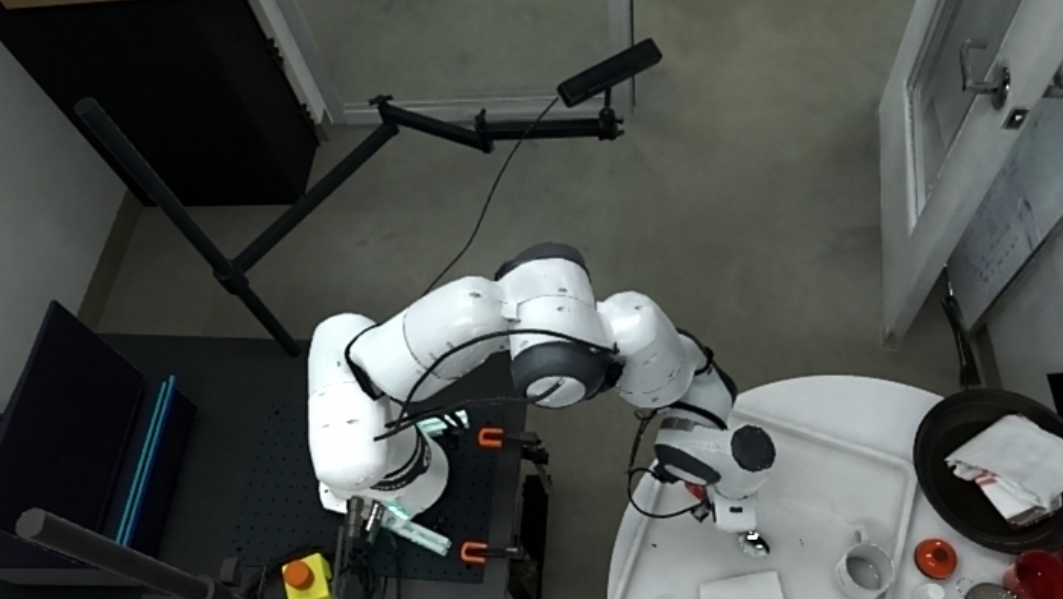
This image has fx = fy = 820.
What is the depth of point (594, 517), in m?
2.295
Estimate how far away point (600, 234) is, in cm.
277.9
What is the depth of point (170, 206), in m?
1.201
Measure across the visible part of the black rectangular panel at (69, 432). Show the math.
Real span ≈ 45.2 cm
Edge pixels: (50, 585), (84, 324)
Span in pixels = sqrt((84 - 50)^2 + (585 - 324)^2) = 263 px
